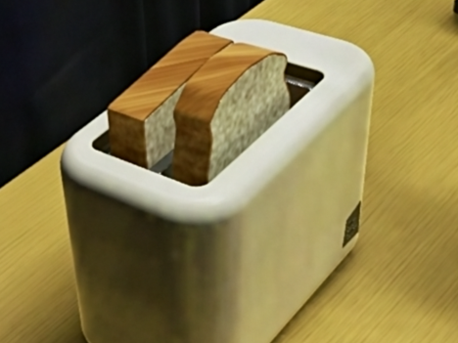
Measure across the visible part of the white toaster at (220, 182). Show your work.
Actual span ≈ 26.6 cm
Edges: (86, 336), (344, 41)
Apparent span = √((344 - 86)² + (336 - 41)²) = 392 px
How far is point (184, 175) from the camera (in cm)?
56.6
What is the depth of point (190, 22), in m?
1.47
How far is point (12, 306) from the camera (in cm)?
71.9
